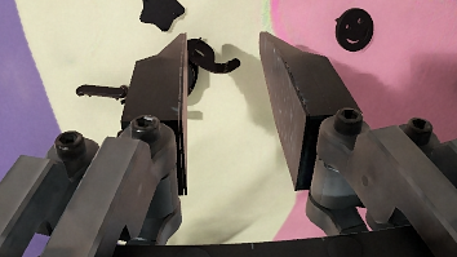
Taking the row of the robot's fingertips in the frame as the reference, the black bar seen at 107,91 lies below it.
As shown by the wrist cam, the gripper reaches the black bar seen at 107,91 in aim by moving down.
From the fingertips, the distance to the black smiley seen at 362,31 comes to 6.7 centimetres.
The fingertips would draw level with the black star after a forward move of 1.9 centimetres.
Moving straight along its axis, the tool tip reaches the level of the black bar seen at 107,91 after 0.7 centimetres.
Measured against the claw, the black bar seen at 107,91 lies left.
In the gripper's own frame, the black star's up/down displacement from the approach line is 0.2 centimetres up.
